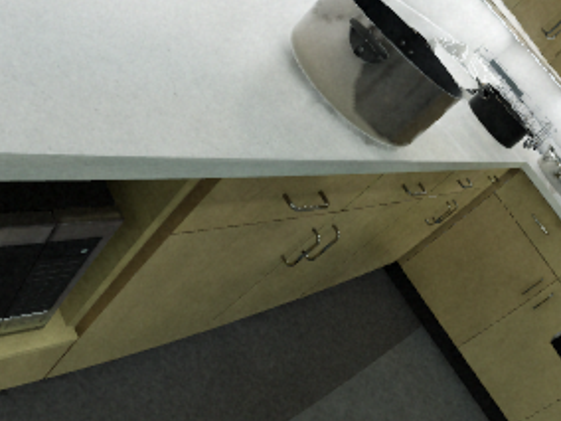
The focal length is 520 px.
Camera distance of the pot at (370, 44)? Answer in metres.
I'd estimate 0.67 m.
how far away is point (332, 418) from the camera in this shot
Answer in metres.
Depth: 1.61 m.
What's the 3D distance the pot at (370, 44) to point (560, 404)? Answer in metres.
That's roughly 1.94 m.
